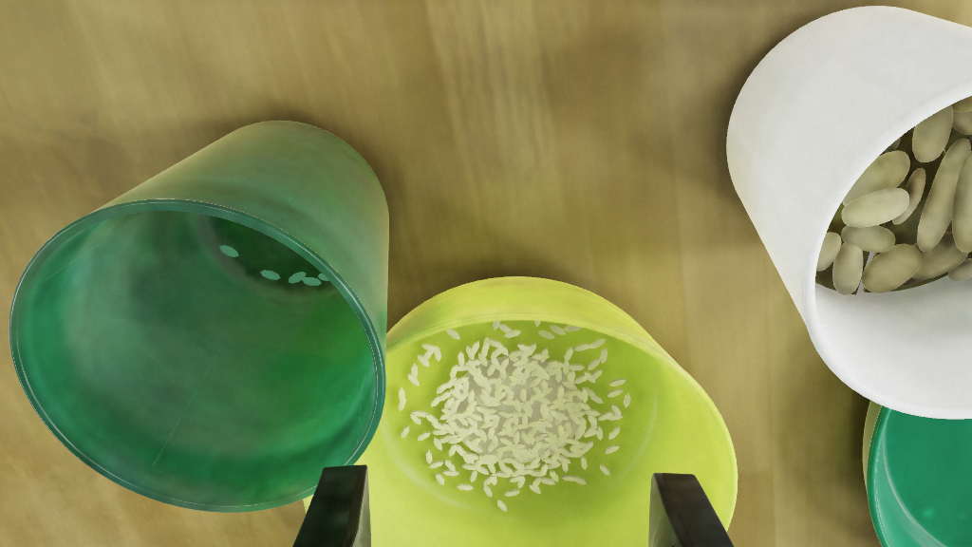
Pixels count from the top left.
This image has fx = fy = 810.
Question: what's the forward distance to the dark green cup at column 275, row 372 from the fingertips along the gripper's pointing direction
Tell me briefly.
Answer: 3.1 inches from the fingertips.

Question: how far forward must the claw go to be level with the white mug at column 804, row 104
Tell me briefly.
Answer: About 2.0 inches along the axis.

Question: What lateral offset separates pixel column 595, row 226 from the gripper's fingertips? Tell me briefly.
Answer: Close to 1.1 inches right.

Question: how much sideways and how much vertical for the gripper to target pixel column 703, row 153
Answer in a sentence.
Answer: You'd go 2.2 inches right and 2.0 inches up.

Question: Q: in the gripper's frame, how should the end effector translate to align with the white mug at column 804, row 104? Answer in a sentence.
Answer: It needs 2.5 inches right and 2.6 inches up.

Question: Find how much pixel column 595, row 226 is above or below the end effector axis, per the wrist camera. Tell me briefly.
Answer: Should be 1.2 inches up.

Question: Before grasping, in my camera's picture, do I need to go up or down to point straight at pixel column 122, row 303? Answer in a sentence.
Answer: Camera frame says up.

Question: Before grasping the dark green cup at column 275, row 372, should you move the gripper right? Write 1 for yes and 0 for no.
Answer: 0

